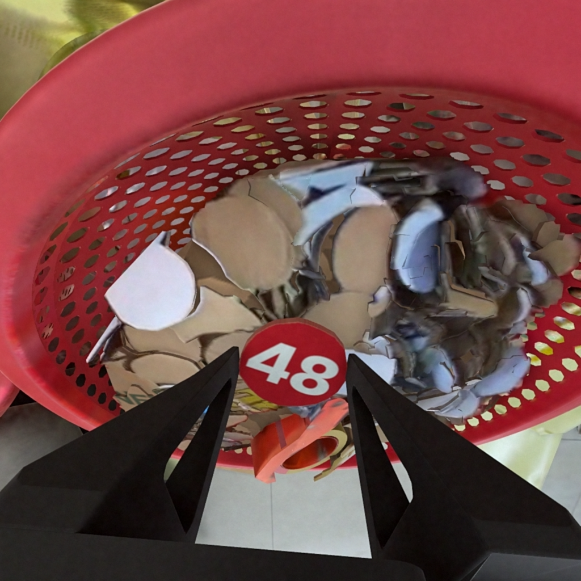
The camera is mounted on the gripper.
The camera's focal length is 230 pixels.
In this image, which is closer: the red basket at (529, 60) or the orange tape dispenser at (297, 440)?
The red basket.
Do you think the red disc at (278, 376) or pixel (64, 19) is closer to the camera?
The red disc at (278, 376).
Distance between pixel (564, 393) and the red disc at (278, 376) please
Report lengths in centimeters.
24.9 cm.
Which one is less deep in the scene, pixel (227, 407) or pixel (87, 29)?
Pixel (227, 407).
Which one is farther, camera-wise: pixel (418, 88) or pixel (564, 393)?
Pixel (564, 393).
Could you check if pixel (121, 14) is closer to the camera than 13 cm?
No.
